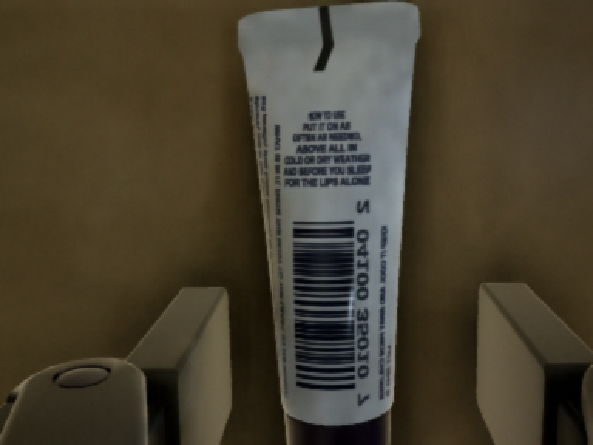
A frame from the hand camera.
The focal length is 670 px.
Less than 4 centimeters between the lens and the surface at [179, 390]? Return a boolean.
false
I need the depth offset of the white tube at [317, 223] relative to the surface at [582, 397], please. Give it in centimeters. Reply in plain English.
It's 3.4 centimeters farther away.
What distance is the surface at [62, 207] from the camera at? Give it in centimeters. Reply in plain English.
I'd say 11.5 centimeters.
